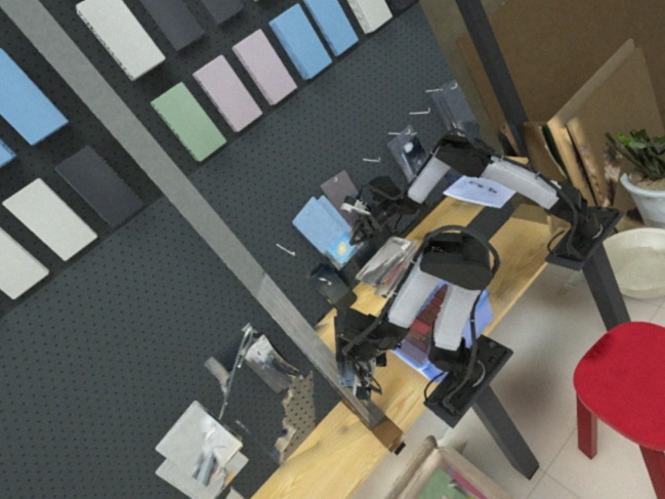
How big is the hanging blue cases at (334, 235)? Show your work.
True span ≈ 21.5 cm
Opposite edges: (304, 205), (353, 255)
Span in pixels = √((353 − 304)² + (255 − 205)²) = 70 px
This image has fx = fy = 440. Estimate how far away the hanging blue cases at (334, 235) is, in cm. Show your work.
Depth = focal length × true span ÷ span in pixels = 440 × 21.5 ÷ 70 = 135.1 cm
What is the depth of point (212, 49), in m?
1.150
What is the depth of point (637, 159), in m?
1.475
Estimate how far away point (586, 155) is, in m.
1.427
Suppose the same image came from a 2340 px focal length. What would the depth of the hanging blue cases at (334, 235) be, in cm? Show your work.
Depth = focal length × true span ÷ span in pixels = 2340 × 21.5 ÷ 70 = 718.7 cm
